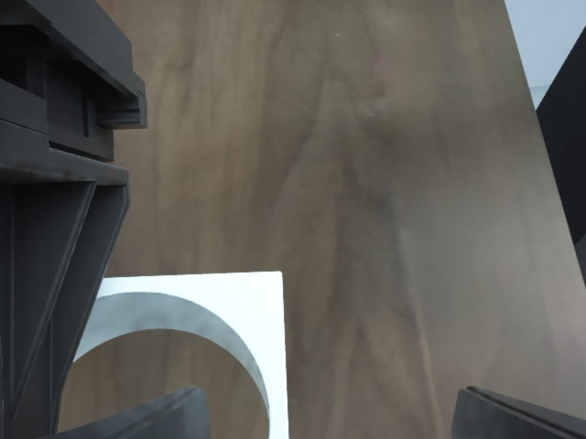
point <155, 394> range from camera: 27.3 centimeters.
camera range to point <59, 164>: 9.9 centimeters.
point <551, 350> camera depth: 28.5 centimeters.
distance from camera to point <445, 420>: 27.0 centimeters.
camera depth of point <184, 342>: 28.4 centimeters.
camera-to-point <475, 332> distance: 28.8 centimeters.
